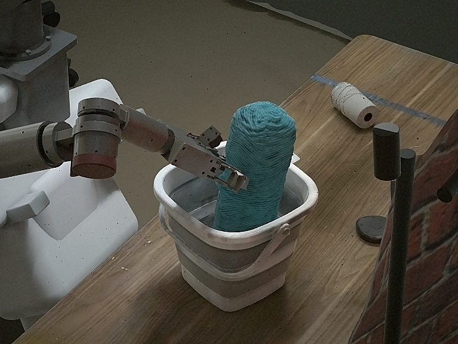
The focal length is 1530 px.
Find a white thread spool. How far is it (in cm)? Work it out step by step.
Pixel: (351, 100)
Edge pixels: (334, 87), (373, 123)
Size in the image = √((373 - 334)² + (123 - 87)²) = 53 px
True size ≈ 11.1 cm
Distance = focal length × true size / size in the image = 1530 × 11.1 / 53 = 320.4 cm
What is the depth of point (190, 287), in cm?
264.4
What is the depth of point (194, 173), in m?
2.409
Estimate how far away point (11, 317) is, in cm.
304.5
